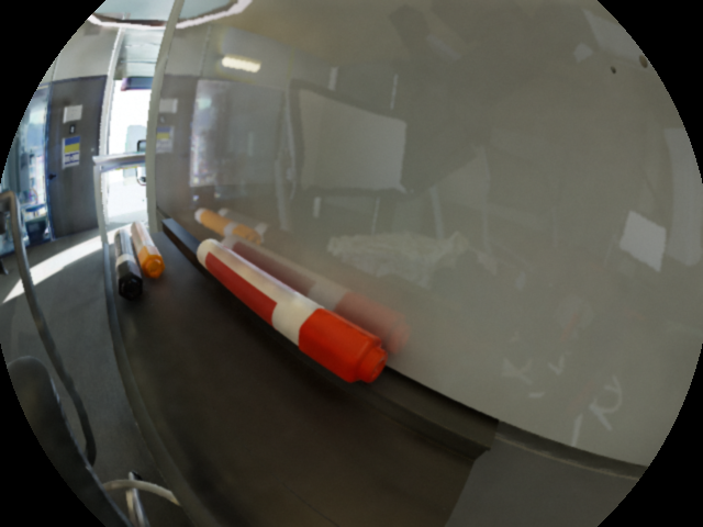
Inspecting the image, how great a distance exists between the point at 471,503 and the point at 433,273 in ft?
0.402

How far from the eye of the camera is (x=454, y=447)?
0.203 feet

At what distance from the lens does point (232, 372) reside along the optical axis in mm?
83

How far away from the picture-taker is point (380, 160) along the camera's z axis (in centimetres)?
6.4

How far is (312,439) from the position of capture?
2.54 inches

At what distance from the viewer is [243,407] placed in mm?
70

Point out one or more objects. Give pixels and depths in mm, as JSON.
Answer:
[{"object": "red marker", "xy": [275, 299], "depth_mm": 87}, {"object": "orange marker", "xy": [136, 233], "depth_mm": 155}, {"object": "black-labelled marker", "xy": [123, 254], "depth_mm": 117}]

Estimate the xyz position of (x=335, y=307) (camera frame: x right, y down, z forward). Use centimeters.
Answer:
(-0.6, 1.6, 8.9)

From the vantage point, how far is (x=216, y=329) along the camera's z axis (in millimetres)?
104

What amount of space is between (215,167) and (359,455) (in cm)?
15.3

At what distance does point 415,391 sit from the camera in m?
0.075

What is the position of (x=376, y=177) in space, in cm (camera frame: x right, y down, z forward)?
(0.7, -2.4, 6.6)

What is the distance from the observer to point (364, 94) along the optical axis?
0.198 ft

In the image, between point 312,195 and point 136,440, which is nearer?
point 312,195

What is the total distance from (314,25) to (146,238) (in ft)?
0.595

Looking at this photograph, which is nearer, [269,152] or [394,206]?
[394,206]

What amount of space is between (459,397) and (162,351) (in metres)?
0.119
